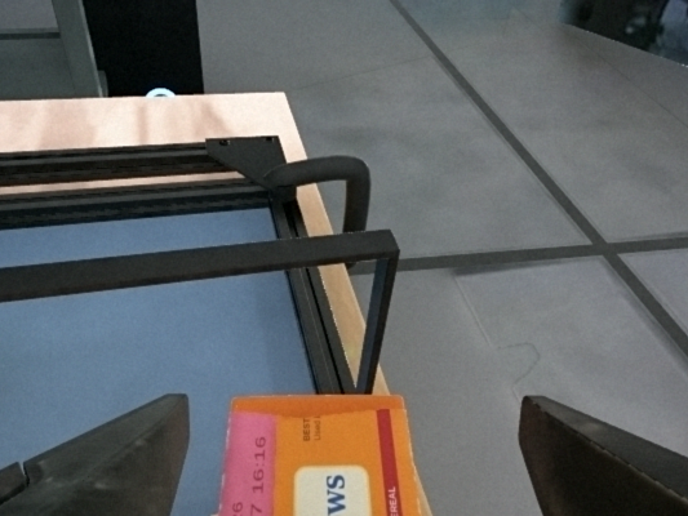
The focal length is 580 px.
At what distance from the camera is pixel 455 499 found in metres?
1.075

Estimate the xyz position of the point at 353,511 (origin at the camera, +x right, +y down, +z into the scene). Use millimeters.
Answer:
(2, 55, 126)

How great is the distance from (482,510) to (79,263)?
3.535 ft

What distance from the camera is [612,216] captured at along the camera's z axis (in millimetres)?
1776

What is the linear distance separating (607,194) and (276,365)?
1.783 m

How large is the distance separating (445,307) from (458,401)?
273 millimetres

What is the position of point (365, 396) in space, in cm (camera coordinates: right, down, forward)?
(0.6, 3.6, 14.9)

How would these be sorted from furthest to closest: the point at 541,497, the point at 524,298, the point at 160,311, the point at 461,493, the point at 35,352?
the point at 524,298, the point at 461,493, the point at 160,311, the point at 35,352, the point at 541,497

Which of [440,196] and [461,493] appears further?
[440,196]

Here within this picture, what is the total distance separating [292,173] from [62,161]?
181 mm

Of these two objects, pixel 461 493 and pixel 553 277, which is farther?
pixel 553 277

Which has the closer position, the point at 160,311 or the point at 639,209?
the point at 160,311

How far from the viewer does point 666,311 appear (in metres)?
1.485

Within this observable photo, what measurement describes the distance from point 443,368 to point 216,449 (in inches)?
40.93

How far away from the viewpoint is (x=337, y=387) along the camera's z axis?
330mm

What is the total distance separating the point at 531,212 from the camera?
1756 mm

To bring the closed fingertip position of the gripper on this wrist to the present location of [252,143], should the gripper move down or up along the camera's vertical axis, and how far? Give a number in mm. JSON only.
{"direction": "up", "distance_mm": 127}

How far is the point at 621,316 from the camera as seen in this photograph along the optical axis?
1458 mm

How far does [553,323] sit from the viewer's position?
56.04 inches

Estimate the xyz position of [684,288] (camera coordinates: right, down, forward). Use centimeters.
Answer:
(94.0, 8.4, 155.7)

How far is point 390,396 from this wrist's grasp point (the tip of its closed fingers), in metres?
0.042

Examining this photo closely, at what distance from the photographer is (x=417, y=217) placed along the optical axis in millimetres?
1691

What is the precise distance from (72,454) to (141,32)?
179.9cm

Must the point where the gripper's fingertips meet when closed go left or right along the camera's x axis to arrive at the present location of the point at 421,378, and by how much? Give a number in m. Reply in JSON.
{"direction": "right", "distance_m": 0.169}

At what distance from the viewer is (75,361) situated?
13.52 inches

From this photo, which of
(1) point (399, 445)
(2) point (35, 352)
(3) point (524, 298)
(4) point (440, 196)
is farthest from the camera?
(4) point (440, 196)

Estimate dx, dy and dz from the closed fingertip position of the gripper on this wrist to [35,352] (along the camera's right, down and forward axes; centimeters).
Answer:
(-18.2, 2.4, 23.7)
